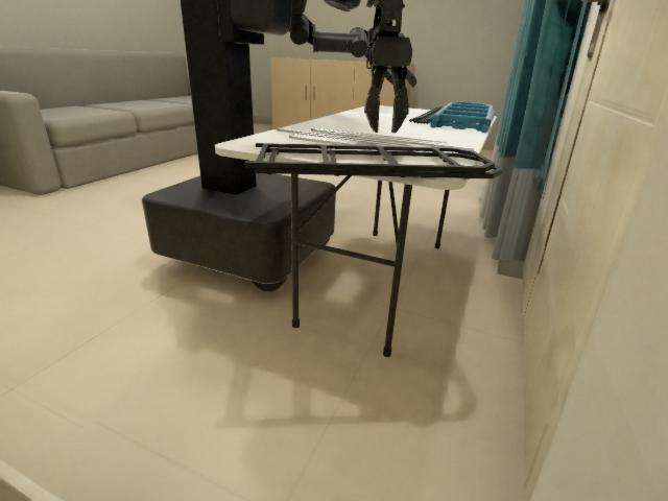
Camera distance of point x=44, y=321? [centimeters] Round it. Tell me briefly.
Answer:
Maybe 129cm.
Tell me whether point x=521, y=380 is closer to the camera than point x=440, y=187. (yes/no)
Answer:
no
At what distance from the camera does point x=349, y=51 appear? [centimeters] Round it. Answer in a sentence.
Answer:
That's 166cm.
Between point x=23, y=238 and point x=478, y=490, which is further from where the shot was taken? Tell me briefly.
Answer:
point x=23, y=238
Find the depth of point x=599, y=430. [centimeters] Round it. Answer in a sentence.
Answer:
I'd say 29cm.
